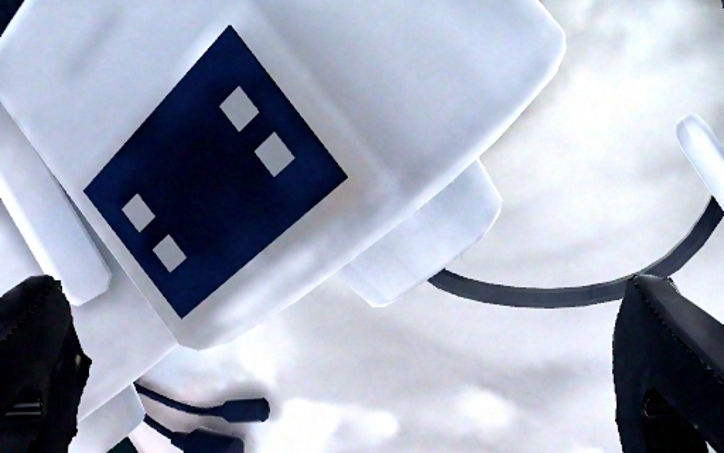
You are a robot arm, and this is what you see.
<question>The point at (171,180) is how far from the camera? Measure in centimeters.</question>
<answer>15.5 centimeters</answer>
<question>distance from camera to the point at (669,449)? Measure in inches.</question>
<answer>3.4 inches</answer>
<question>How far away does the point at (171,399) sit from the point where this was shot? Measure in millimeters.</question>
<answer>362 millimeters</answer>
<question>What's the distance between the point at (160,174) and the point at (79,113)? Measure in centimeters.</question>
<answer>2.4 centimeters</answer>
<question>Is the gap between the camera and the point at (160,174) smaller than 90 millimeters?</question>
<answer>no</answer>
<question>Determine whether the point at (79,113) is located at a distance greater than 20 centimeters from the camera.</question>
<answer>no</answer>
